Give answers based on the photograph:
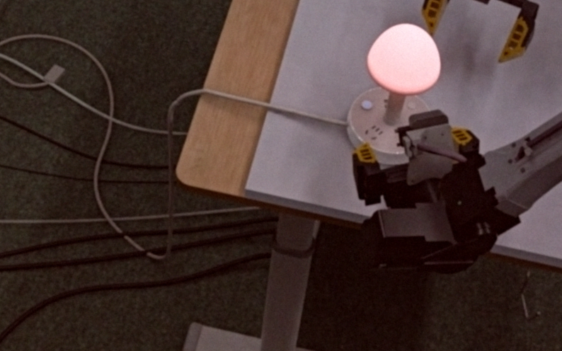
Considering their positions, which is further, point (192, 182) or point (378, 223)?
point (192, 182)

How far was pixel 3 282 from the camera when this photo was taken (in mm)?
2051

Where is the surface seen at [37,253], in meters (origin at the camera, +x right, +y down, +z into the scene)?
(-0.453, 0.146, 2.090)

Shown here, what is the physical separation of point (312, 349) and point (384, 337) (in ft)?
0.442

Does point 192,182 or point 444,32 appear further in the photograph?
point 444,32

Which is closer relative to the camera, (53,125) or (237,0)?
(237,0)

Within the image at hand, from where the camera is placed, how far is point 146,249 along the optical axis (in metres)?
2.112

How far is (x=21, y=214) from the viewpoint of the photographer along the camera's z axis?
2137 mm

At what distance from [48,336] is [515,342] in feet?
2.769

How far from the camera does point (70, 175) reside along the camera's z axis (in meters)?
2.196

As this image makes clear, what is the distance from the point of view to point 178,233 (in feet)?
6.991

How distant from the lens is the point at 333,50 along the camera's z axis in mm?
1604

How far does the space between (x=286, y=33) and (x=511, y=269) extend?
76.6 centimetres

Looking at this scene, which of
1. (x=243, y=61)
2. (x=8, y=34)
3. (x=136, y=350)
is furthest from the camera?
(x=8, y=34)

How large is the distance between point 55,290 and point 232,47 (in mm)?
675

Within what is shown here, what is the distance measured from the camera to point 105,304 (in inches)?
80.27

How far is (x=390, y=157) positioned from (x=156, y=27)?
1.087 meters

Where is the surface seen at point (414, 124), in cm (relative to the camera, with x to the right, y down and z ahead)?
(15.1, -5.7, 127.3)

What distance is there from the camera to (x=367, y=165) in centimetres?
132.0

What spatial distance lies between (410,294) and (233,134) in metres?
0.701

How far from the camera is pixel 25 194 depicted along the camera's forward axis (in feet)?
7.096

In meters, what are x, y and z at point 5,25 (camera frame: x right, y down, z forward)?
(-0.593, -0.324, 2.409)

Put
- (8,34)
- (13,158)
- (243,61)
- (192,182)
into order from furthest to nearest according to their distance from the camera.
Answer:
(8,34), (13,158), (243,61), (192,182)
